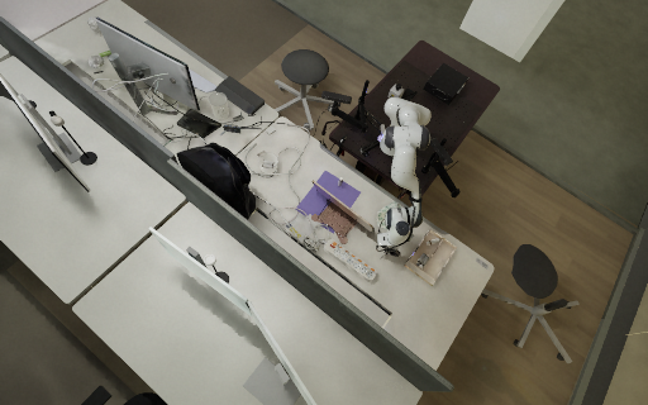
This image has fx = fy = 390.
How far is it from the wooden tray @ (429, 270) over to the white power strip @ (343, 252)? Answer in metres. No need to be exact. Leave out the unit. Answer: 0.5
Answer this for the image: the monitor @ (146, 57) closer to the camera than the dark flat slab @ (239, 98)? Return a boolean. Answer: True
Is distance camera to the spot at pixel (270, 180) smaller than 5 meters? Return a boolean. Answer: True
Pick the nearer of the spot at pixel (465, 181) and the flat black box @ (187, 123). Answer: flat black box @ (187, 123)
